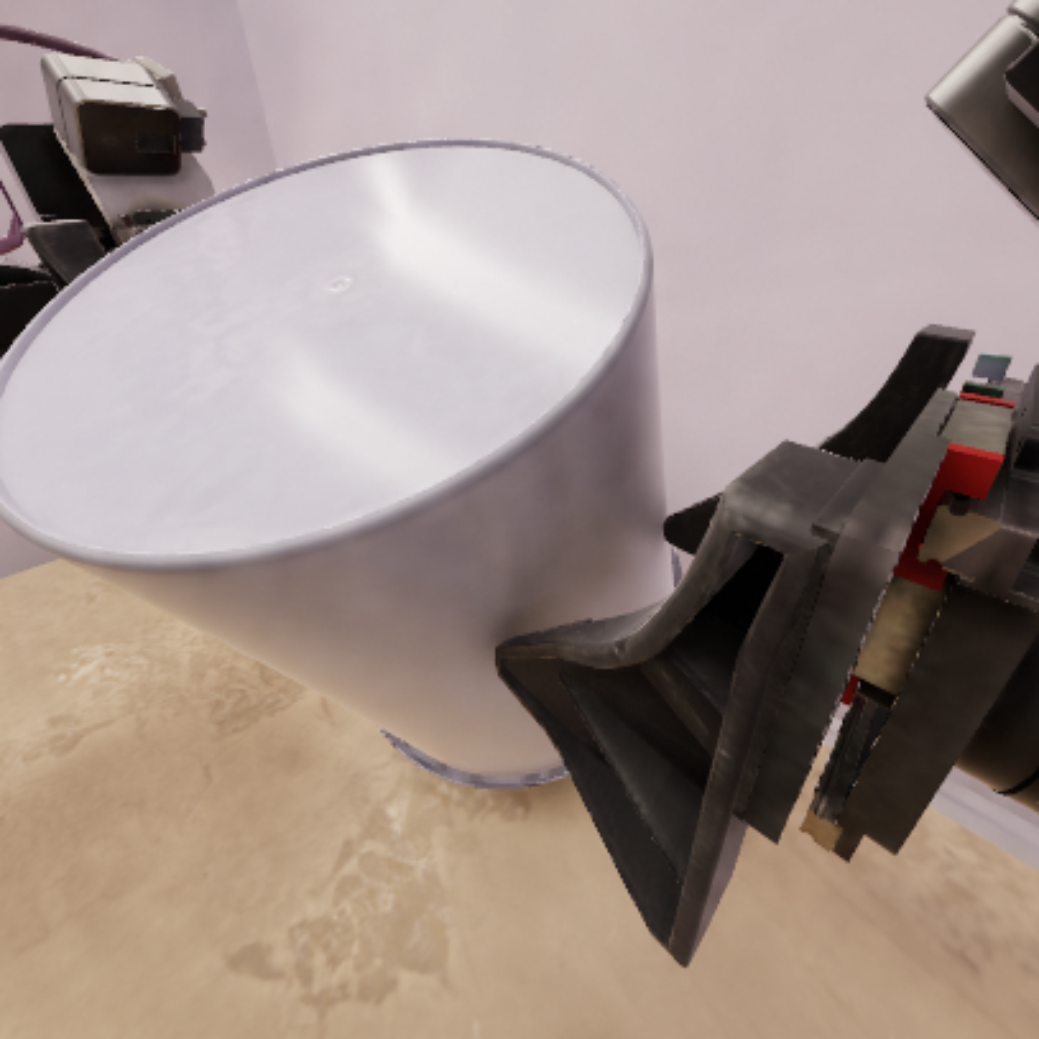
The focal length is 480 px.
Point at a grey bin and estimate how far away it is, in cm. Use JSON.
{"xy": [328, 422], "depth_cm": 11.3}
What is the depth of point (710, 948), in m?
0.27
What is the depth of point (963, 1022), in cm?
24.3
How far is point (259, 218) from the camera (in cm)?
18.0
